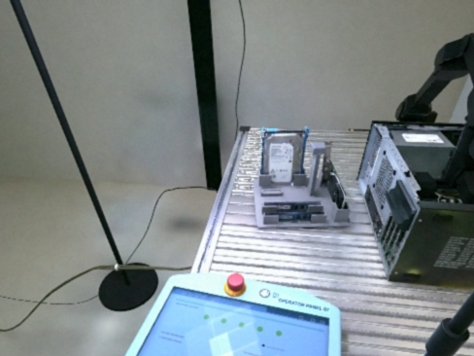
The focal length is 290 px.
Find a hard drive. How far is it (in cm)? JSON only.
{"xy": [284, 157], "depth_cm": 75.4}
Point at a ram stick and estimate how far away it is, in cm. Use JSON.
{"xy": [302, 215], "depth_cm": 66.6}
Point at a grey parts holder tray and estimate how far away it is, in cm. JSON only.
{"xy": [263, 194], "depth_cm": 75.8}
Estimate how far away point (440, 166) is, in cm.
66.5
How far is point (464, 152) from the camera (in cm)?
53.8
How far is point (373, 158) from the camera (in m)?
0.740
